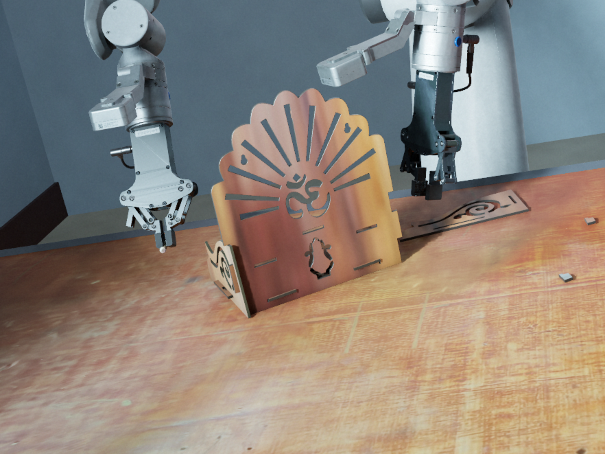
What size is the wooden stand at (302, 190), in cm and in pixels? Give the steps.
Real size ≈ 19.8 cm
Opposite edges: (217, 222), (387, 159)
Apparent size = √((387 − 217)² + (222 − 159)²) = 181 px
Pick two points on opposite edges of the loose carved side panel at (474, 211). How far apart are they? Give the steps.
Real size ≈ 13.7 cm
Opposite edges: (410, 227), (520, 200)
Apparent size = √((520 − 410)² + (227 − 200)²) = 113 px
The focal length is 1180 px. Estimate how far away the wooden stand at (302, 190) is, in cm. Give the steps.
Depth = focal length × real size / apparent size = 1180 × 19.8 / 181 = 129.1 cm
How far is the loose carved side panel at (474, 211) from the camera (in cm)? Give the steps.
Depth = focal length × real size / apparent size = 1180 × 13.7 / 113 = 143.1 cm
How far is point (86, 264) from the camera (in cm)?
154.8
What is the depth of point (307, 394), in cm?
106.2
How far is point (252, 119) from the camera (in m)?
1.214
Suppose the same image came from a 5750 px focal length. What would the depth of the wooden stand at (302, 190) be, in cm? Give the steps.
Depth = focal length × real size / apparent size = 5750 × 19.8 / 181 = 629.0 cm
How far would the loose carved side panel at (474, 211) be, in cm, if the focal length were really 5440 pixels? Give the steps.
Depth = focal length × real size / apparent size = 5440 × 13.7 / 113 = 659.5 cm
